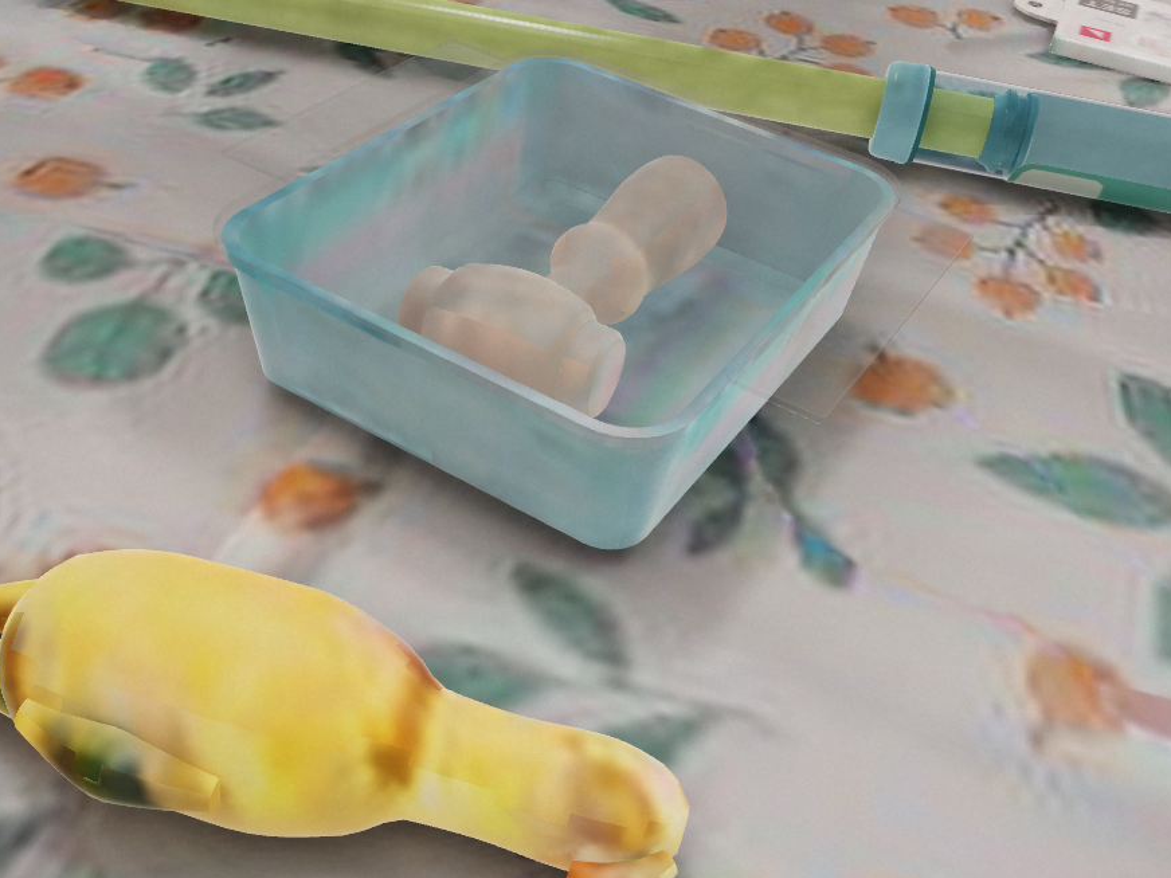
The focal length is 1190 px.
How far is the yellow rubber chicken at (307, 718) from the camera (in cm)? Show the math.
Actual size ≈ 3.9 cm
Opposite edges: (282, 836), (334, 596)
Size in the image = sqrt((334 - 282)^2 + (836 - 596)^2) = 246 px
Depth = focal length * actual size / size in the image = 1190 * 3.9 / 246 = 18.9 cm
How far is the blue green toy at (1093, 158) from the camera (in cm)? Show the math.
Actual size ≈ 3.0 cm
Opposite edges: (1086, 197), (1104, 102)
Size in the image = sqrt((1104 - 1086)^2 + (197 - 102)^2) = 97 px
Depth = focal length * actual size / size in the image = 1190 * 3.0 / 97 = 36.8 cm
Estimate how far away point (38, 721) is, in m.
0.187
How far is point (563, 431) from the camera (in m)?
0.233
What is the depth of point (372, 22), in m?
0.406
